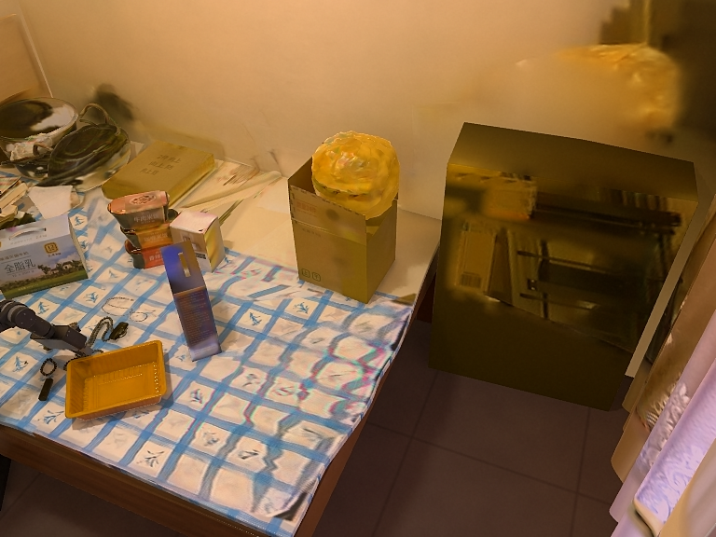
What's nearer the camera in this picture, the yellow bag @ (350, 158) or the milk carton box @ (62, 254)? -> The yellow bag
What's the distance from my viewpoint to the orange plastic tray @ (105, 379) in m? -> 1.86 metres
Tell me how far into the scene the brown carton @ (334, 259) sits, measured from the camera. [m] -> 2.03 metres
